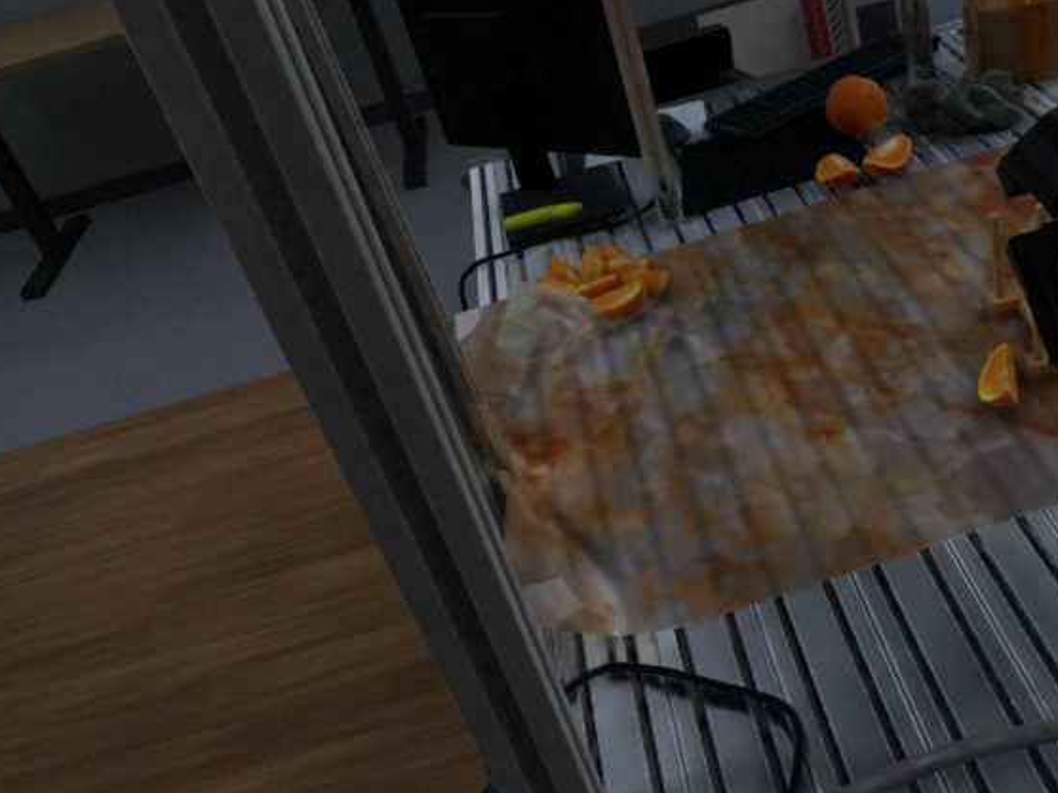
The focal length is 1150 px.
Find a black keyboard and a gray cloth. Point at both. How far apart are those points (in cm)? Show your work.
Black keyboard: pixel (790, 109), depth ≈ 161.3 cm
Gray cloth: pixel (967, 96), depth ≈ 149.8 cm
Offset in the image plane ≈ 21.6 cm
Depth offset = 161.3 - 149.8 = 11.5 cm
Total distance = √(offset in the image plane² + depth offset²) = √(21.6² + 11.5²) = 24.5 cm
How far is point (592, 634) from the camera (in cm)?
87.3
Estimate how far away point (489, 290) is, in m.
1.43
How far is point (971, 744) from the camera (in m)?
0.70
